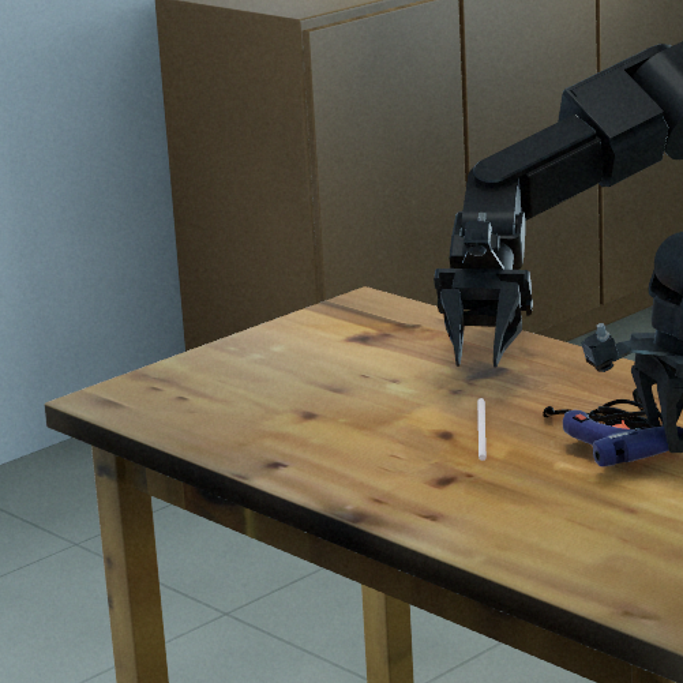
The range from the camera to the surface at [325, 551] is 2.09 m.
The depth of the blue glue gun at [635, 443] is 2.04 m.
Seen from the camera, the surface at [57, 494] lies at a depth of 3.87 m.
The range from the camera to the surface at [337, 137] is 3.84 m.
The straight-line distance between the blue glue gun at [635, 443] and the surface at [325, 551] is 0.33 m.
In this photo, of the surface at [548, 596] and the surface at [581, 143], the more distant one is the surface at [581, 143].
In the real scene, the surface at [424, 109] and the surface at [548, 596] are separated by 2.26 m, point to point.
